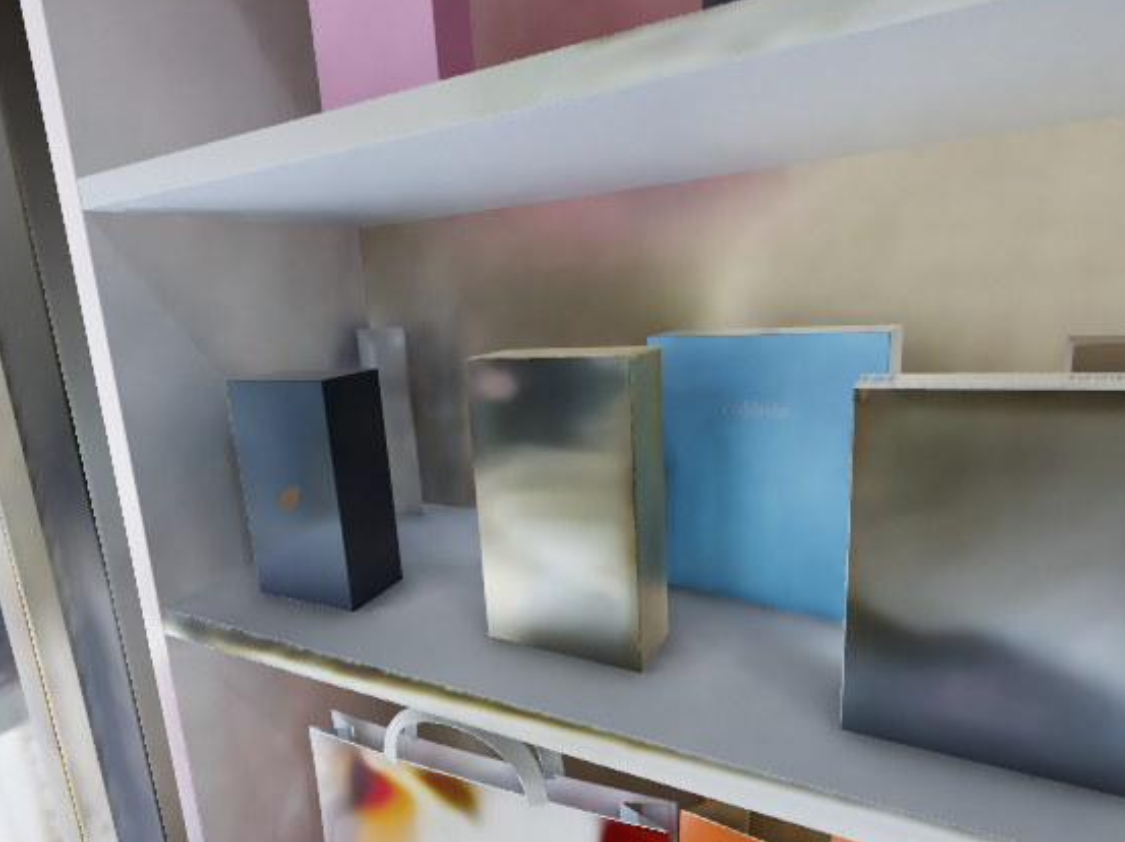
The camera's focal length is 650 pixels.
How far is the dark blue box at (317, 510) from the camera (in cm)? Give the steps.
Physical span: about 13.0 cm
Endpoints: (301, 370), (329, 607)
Span in the image = sqrt((329 - 301)^2 + (607 - 370)^2) = 239 px
Distance from the camera = focal length * physical span / span in the image = 650 * 13.0 / 239 = 35.4 cm
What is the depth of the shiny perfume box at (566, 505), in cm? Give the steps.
Physical span: about 13.8 cm
Endpoints: (562, 348), (570, 656)
Span in the image = sqrt((570 - 562)^2 + (656 - 348)^2) = 308 px
Distance from the camera = focal length * physical span / span in the image = 650 * 13.8 / 308 = 29.1 cm
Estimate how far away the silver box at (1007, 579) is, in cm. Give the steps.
Physical span: about 12.7 cm
Endpoints: (1000, 768), (1015, 374)
Span in the image = sqrt((1015 - 1000)^2 + (768 - 374)^2) = 394 px
Distance from the camera = focal length * physical span / span in the image = 650 * 12.7 / 394 = 21.0 cm
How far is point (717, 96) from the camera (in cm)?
20.9
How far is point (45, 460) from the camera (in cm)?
42.8
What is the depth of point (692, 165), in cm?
33.3
